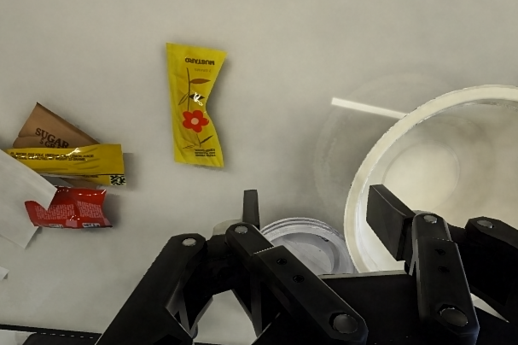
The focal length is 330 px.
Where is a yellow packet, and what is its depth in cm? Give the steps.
Pixel: (206, 65)
Endpoints: (192, 163), (196, 47)
Apparent size = √((196 - 192)² + (163 - 47)²) = 116 px
Physical size ≈ 7.6 cm
Depth = focal length · physical size / apparent size = 330 · 7.6 / 116 = 21.6 cm
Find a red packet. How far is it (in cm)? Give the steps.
Pixel: (78, 202)
Endpoints: (25, 207), (102, 207)
Apparent size = 102 - 25 = 77 px
Physical size ≈ 5.5 cm
Depth = focal length · physical size / apparent size = 330 · 5.5 / 77 = 23.6 cm
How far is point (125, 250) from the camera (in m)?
0.27
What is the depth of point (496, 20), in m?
0.22
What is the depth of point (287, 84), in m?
0.22
